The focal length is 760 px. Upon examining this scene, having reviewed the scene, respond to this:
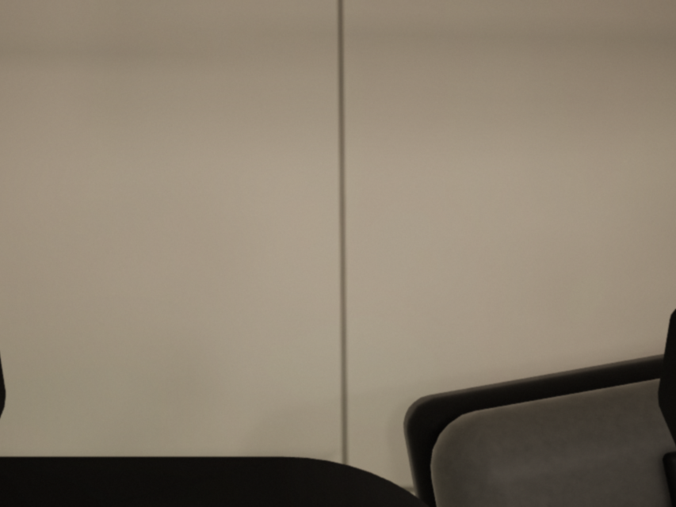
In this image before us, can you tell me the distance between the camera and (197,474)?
21 mm

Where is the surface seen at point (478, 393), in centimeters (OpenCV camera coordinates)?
(10.6, 10.6, 57.6)

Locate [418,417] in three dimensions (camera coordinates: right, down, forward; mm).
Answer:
(60, 123, 568)

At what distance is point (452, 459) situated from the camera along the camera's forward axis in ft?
1.605

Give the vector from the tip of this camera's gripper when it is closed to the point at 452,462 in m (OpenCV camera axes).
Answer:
(0.074, 0.121, 0.386)

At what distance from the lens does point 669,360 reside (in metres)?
0.101

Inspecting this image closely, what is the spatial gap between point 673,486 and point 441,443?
0.469ft

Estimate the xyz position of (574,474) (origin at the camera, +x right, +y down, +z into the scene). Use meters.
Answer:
(0.146, 0.137, 0.472)

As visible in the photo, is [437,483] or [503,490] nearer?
[503,490]

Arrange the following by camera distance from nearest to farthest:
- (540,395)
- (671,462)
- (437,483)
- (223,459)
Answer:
1. (223,459)
2. (671,462)
3. (437,483)
4. (540,395)

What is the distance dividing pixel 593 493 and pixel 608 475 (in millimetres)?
14

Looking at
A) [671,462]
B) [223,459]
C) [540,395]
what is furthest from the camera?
[540,395]

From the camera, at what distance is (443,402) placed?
0.570 metres

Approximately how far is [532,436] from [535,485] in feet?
0.098

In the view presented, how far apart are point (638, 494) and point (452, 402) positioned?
0.473 feet

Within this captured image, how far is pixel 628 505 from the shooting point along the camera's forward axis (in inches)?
18.53

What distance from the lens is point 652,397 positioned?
0.495 meters

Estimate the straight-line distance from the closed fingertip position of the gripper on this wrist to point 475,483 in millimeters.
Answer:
404

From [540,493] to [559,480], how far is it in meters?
0.014

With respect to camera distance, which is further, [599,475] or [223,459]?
[599,475]

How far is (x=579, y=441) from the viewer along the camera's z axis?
478 millimetres

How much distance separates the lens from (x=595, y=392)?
51.5 cm

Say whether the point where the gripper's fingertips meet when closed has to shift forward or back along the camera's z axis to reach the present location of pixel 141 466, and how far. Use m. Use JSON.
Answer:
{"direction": "back", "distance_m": 0.082}

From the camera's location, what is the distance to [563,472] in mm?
472

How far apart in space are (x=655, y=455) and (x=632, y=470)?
17 millimetres
